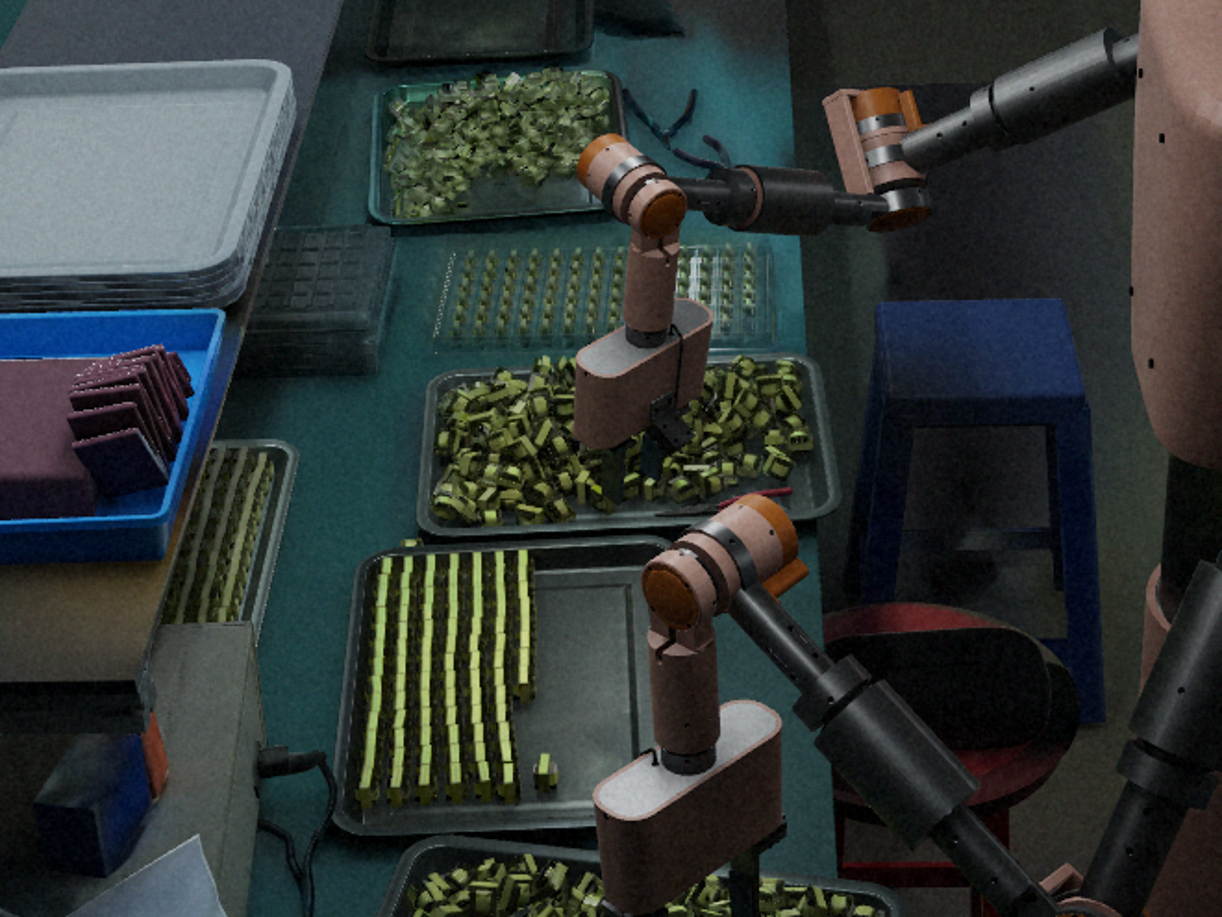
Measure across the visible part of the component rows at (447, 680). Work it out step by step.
Physical span ≈ 12.4 cm
Edge pixels: (366, 673), (510, 687)
Span in the image = √((510 − 366)² + (687 − 673)²) = 145 px
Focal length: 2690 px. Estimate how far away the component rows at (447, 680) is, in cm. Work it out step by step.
Depth = focal length × physical span ÷ span in the image = 2690 × 12.4 ÷ 145 = 230.0 cm
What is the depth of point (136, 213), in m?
2.15
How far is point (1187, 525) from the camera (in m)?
2.08
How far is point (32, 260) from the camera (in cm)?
208.9
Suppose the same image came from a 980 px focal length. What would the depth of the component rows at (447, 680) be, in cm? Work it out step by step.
Depth = focal length × physical span ÷ span in the image = 980 × 12.4 ÷ 145 = 83.8 cm
